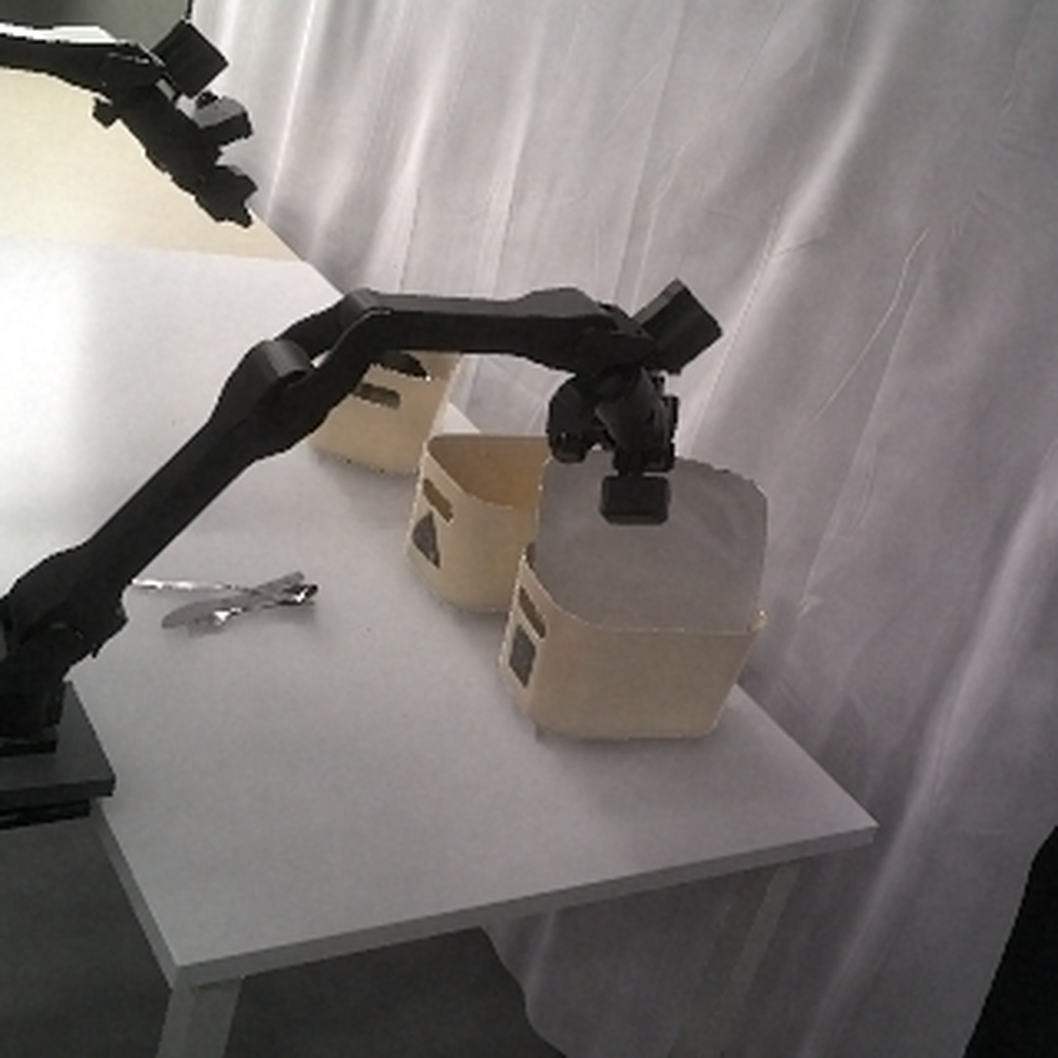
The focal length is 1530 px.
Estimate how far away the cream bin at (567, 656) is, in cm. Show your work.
Real span ~ 24.3 cm
Edges: (506, 628), (730, 691)
Apparent span = sqrt((730 - 506)**2 + (691 - 628)**2) = 233 px
Distance from the camera = focal length * real span / apparent span = 1530 * 24.3 / 233 = 159.6 cm
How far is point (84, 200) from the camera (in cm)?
257.8
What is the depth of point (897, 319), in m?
1.66
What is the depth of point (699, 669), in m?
1.57
